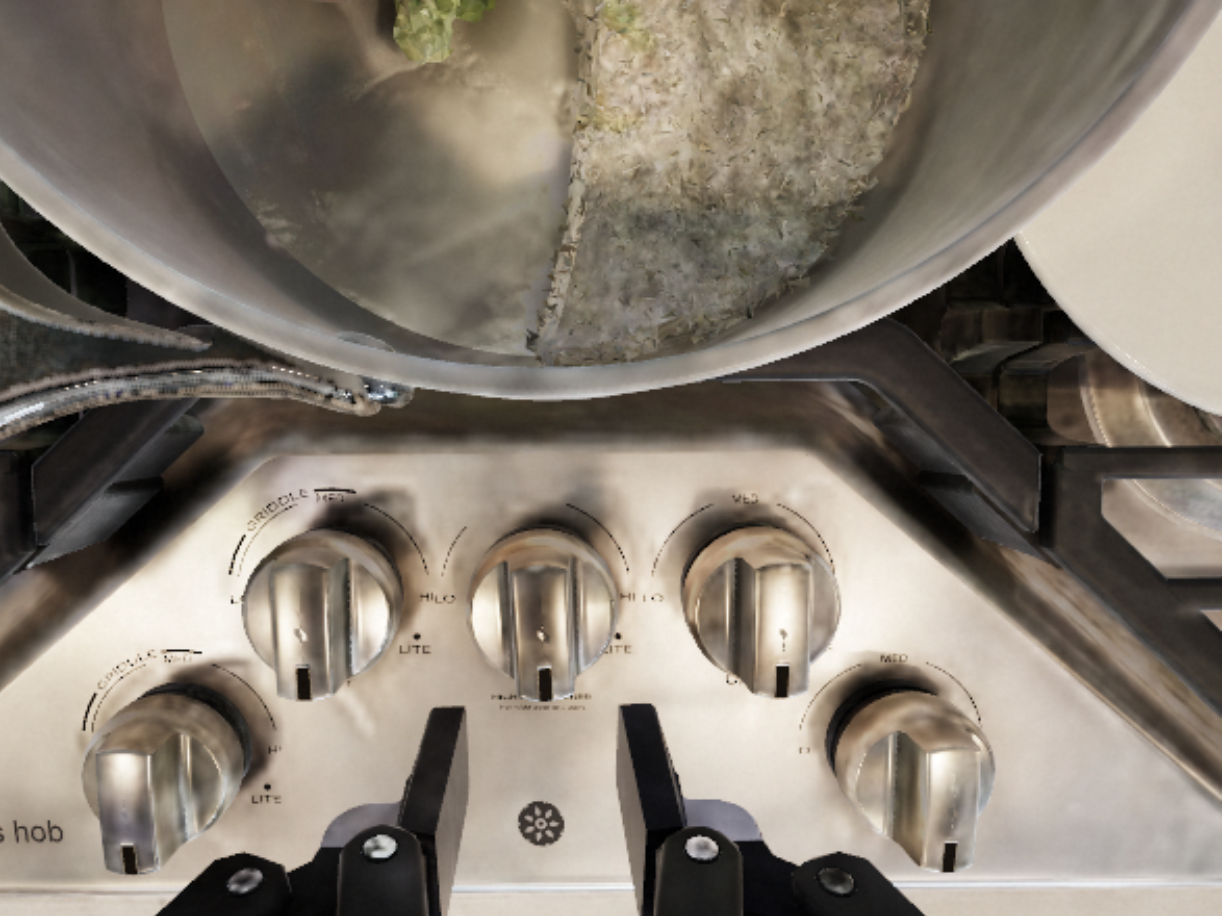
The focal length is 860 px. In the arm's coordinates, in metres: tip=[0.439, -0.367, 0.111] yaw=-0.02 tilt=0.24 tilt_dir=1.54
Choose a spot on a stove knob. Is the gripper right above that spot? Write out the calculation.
Stove knob: pixel (540, 644)
Going straight down, the gripper lands at: (544, 677)
Gap right in the picture ≈ -0.001 m
Gap up in the picture ≈ 0.009 m
Picture right, in the arm's axes = (cos(yaw), sin(yaw)) = (cos(-0.02), sin(-0.02)) = (1.000, -0.020)
Picture up, in the arm's axes = (-sin(yaw), cos(yaw)) = (0.020, 1.000)
Move = gap right × picture right + gap up × picture up = -0.001 × (1.000, -0.020) + 0.009 × (0.020, 1.000) = (-0.001, 0.009) m
Goal = tip + move = (0.439, -0.367) + (-0.001, 0.009) = (0.438, -0.358) m
Length of the move = √((-0.001)² + 0.009²) = 0.009 m
Lined up (within 0.02 m)? 0.009 < 0.02, so yes
